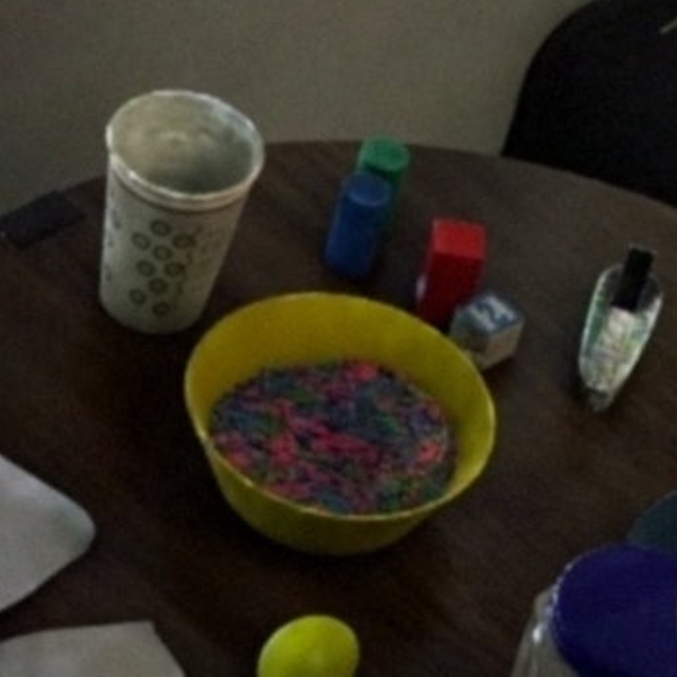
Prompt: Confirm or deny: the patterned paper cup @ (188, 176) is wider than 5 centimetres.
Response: Yes

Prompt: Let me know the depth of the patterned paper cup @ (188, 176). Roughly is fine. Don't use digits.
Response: Two hundred twenty-four centimetres

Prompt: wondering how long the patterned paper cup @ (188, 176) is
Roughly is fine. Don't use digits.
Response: Fourteen centimetres

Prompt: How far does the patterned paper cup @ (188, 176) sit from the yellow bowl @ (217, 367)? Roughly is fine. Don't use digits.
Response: Fourteen centimetres

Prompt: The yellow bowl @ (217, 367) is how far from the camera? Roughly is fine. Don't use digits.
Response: Two hundred sixteen centimetres

